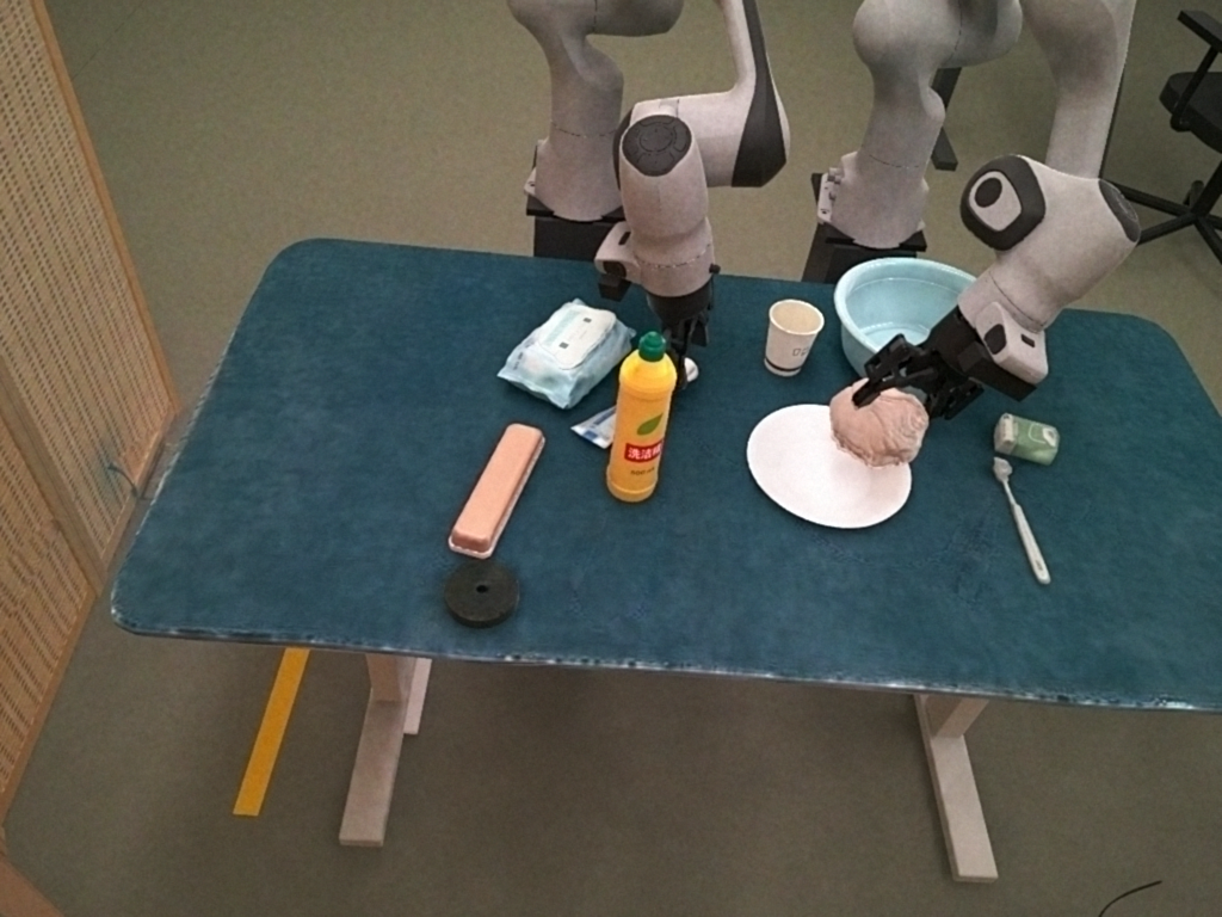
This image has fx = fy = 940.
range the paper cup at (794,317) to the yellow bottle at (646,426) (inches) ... 15.3
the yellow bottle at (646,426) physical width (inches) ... 2.2
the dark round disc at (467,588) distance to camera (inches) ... 40.1
